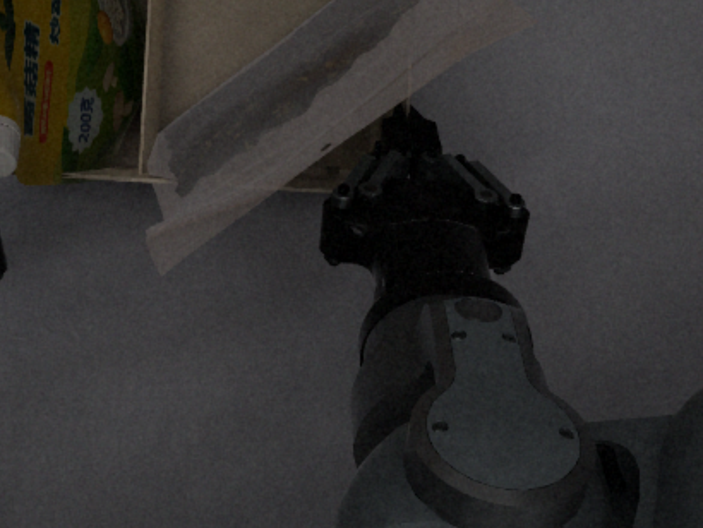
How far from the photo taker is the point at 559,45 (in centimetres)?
75.1

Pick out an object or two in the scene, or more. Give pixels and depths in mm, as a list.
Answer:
- yellow spouted pouch (90,93): 658 mm

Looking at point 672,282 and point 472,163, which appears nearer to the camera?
point 472,163

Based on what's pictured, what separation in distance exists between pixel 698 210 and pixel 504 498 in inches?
16.63

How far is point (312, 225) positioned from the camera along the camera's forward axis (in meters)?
0.754

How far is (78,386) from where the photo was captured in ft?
2.480

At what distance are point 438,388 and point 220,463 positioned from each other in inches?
14.63

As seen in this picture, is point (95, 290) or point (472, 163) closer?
point (472, 163)

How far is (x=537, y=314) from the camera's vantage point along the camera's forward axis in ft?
2.498

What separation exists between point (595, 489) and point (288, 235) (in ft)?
1.194

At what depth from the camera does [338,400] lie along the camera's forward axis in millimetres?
762

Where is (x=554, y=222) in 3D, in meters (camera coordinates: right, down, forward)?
(0.118, -0.025, 0.758)

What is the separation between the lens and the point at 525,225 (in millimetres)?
580

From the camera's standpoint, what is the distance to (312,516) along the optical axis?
76.6cm

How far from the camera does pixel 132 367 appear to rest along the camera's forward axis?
2.481ft

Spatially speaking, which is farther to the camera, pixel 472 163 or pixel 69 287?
pixel 69 287

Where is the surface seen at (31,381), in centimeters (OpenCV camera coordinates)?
(-19.1, 7.0, 75.5)

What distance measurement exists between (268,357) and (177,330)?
0.056 meters
